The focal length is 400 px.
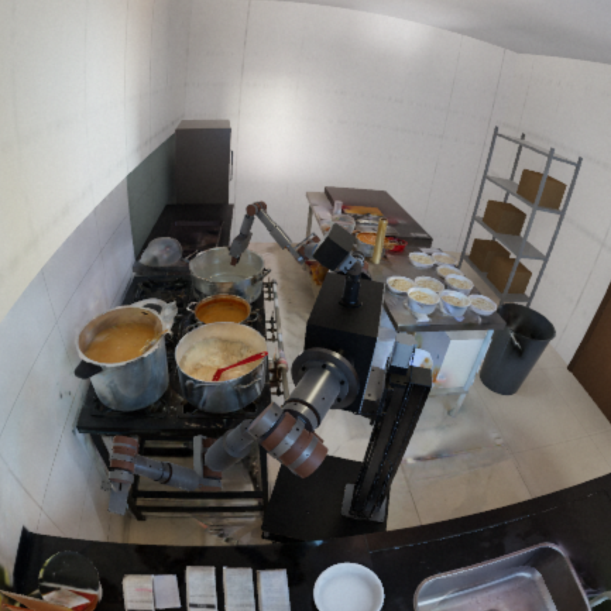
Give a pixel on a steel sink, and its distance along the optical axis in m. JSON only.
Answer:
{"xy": [512, 589], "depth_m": 0.988}

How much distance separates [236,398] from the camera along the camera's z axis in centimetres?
140.8

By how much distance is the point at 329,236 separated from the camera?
0.962m

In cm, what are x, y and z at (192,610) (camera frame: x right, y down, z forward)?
(-30.4, 75.8, 78.5)

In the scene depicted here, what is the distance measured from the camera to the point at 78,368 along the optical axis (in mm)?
1219

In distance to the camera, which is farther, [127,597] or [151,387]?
[151,387]

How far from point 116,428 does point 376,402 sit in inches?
37.40

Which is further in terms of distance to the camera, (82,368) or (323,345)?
(82,368)

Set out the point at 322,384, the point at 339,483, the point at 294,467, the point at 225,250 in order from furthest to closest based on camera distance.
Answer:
the point at 225,250
the point at 339,483
the point at 322,384
the point at 294,467

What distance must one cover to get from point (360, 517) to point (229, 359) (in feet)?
2.827

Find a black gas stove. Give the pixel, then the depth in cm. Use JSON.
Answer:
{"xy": [83, 421], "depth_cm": 134.2}

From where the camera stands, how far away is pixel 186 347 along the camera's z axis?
1552 millimetres

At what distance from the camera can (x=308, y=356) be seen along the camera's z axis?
37.28 inches

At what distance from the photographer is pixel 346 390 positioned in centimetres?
93.2

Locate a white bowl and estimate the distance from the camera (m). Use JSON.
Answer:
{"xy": [342, 601], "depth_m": 0.841}

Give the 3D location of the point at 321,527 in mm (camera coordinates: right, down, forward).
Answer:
(52, 925, 1508)

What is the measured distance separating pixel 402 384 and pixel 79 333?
115.4 cm

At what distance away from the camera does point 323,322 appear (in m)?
1.000

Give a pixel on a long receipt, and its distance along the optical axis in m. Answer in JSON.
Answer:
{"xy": [237, 599], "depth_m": 0.831}

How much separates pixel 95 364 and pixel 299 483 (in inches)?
40.12

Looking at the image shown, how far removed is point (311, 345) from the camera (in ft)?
3.354
